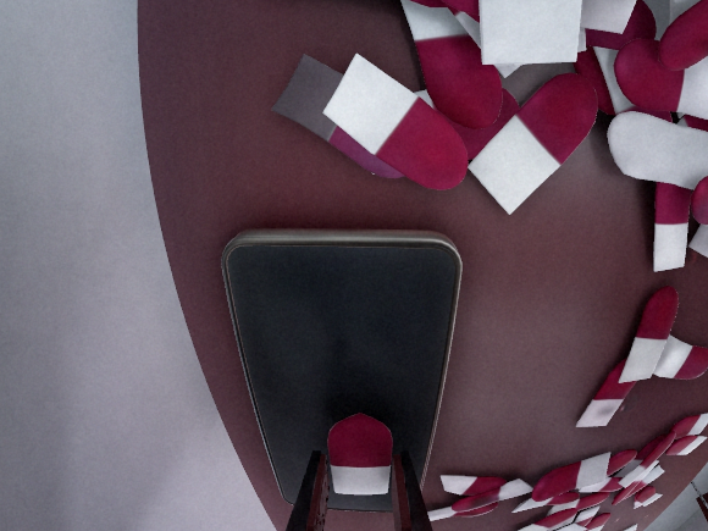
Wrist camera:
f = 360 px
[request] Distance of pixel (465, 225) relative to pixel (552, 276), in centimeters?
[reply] Roughly 4.1 cm
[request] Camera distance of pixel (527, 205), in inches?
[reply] Roughly 4.4 in
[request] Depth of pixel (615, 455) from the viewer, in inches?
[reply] Roughly 6.5 in
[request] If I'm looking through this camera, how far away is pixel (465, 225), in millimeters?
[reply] Roughly 117 mm
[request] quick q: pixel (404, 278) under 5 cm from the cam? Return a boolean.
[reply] False
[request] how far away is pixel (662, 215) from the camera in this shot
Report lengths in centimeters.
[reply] Roughly 9.8 cm
